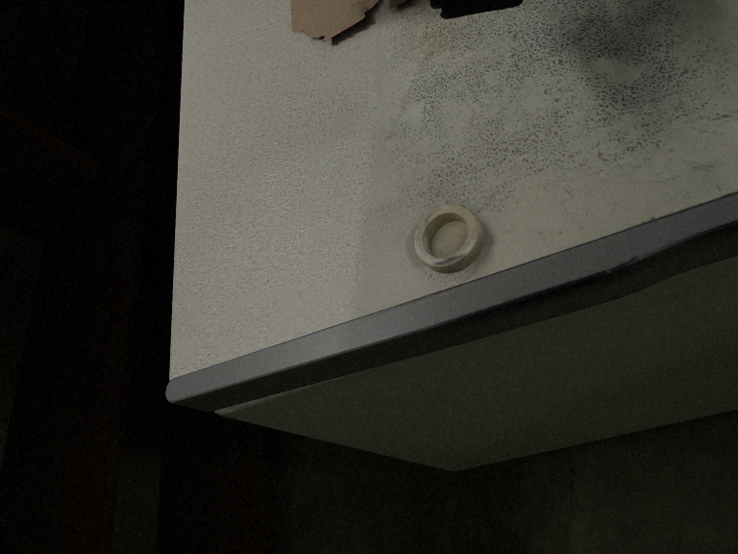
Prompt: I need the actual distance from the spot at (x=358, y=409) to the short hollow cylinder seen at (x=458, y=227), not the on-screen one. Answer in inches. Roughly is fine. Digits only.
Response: 12

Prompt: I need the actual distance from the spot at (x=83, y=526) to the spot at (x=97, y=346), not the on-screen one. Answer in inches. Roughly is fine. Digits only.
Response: 14

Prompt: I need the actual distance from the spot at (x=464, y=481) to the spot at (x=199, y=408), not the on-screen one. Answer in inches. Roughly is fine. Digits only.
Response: 32

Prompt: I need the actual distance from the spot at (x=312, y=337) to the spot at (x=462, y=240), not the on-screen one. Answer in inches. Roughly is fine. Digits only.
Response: 7

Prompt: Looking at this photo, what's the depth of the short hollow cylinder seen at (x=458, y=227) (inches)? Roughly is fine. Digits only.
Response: 22

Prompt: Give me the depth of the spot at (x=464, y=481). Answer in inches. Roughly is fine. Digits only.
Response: 52

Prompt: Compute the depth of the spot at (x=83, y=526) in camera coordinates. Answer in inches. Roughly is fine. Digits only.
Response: 42

